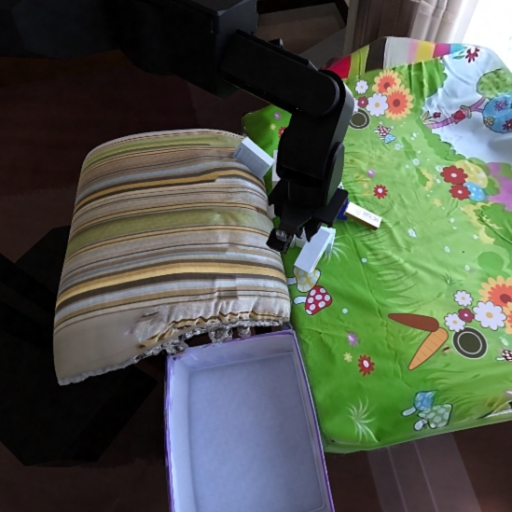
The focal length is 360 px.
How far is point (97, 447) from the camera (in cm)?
107.7
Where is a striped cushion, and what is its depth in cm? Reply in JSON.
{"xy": [186, 275], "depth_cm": 63.3}
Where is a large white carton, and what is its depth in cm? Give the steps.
Pixel: (319, 242)
Opposite edges: (302, 269), (324, 229)
Apparent span = √((324 - 302)² + (269 - 229)²) = 46 px
True span ≈ 8.5 cm
Distance = focal length × true span / apparent span = 360 × 8.5 / 46 = 66.5 cm
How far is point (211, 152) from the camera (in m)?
0.814
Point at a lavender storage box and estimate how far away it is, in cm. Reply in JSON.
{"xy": [246, 465], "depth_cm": 70.4}
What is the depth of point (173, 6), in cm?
41.4
